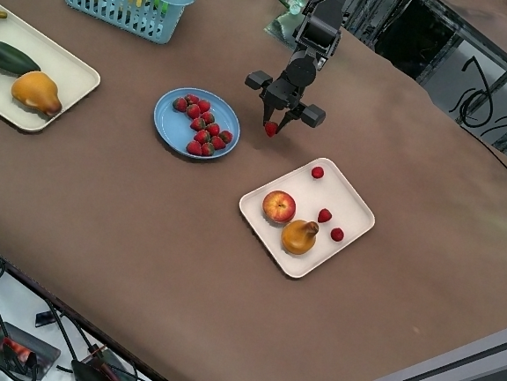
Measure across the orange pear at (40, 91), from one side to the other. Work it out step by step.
Physical span ≈ 7.1 cm
Edge pixels: (29, 107), (50, 78)
Span in the image = √((50 - 29)² + (107 - 78)²) = 36 px
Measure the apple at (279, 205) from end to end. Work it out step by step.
Physical span ≈ 7.4 cm
Edge pixels: (279, 190), (279, 223)
Span in the image = 223 - 190 = 33 px
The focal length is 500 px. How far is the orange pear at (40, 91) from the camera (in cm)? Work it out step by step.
Depth = focal length · physical span / span in the image = 500 · 7.1 / 36 = 98.6 cm
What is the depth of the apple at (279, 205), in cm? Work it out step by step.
Depth = focal length · physical span / span in the image = 500 · 7.4 / 33 = 112.1 cm
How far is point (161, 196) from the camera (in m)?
1.048
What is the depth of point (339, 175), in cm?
126.7
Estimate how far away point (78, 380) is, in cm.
79.1
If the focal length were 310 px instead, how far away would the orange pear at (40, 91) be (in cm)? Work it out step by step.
Depth = focal length · physical span / span in the image = 310 · 7.1 / 36 = 61.1 cm
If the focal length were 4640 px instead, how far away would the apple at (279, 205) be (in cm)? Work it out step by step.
Depth = focal length · physical span / span in the image = 4640 · 7.4 / 33 = 1040.5 cm
